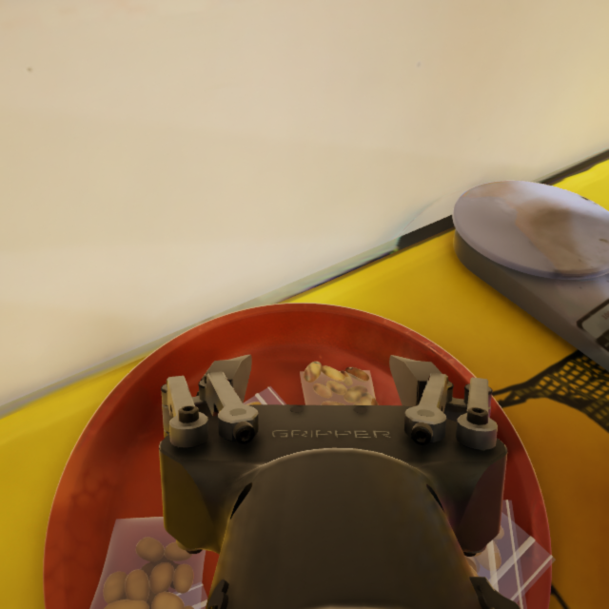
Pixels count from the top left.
How far from the camera would you say the spot at column 409, row 362 is? Answer in a sentence.
The spot at column 409, row 362 appears at a camera distance of 194 mm.
Which sits closer to the camera, the spot at column 418, row 552 or the spot at column 281, row 314, in this frame? Answer in a sentence.
Weighing the spot at column 418, row 552 against the spot at column 281, row 314 for camera distance, the nearer is the spot at column 418, row 552.
Camera-to-spot at column 377, row 485 range? Answer in a sentence.
The spot at column 377, row 485 has a depth from the camera of 78 mm.
How far does the spot at column 437, row 245 sit from the spot at column 46, row 507? Answer in a sentence.
The spot at column 46, row 507 and the spot at column 437, row 245 are 369 mm apart.
